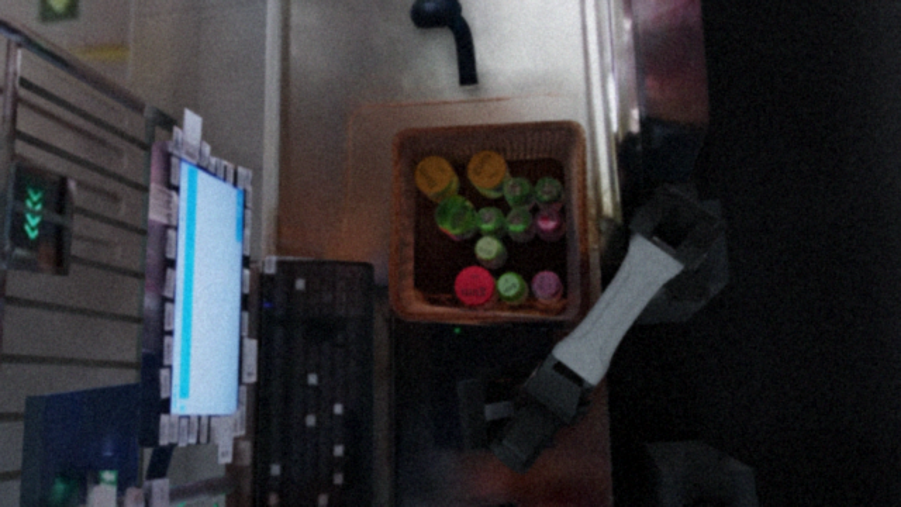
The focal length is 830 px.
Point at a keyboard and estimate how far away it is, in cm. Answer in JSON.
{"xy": [321, 404], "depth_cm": 121.0}
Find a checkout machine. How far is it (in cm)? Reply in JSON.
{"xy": [185, 242], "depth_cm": 96.9}
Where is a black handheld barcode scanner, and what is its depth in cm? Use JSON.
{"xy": [452, 17], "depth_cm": 148.8}
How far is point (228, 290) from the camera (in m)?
1.074
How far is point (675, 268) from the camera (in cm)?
95.3
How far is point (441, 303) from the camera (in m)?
1.437
